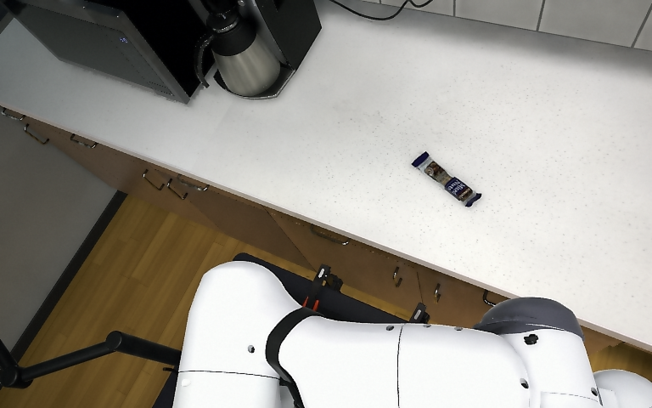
(1) So is the snack bar at pixel (460, 192) further from the camera than 120 cm, would you say?
Solution: No
(2) What's the distance from my viewpoint to the steel coffee carafe at pixel (234, 48) in cm? Roughly is fine.
Solution: 111
(3) From this vantage point, how far off is the low door at pixel (266, 230) in cm? Roughly is fine.
Solution: 155
(4) Tell me the distance between the camera and the spot at pixel (535, 259). [cm] Roughly is fine.
Solution: 92
(5) What's the length of the vector from the spot at pixel (416, 56) to the steel coffee carafe at pixel (234, 48) in cm? Roughly is fine.
Solution: 44
(6) Under 70 cm from the camera, the spot at pixel (69, 64)?
Solution: No
(7) How much more distant from the viewpoint is the spot at pixel (40, 327) than the spot at pixel (284, 159) in cm? Roughly is fine.
Solution: 96
(8) Is the spot at pixel (416, 56) at less than 300 cm from the camera?
Solution: Yes
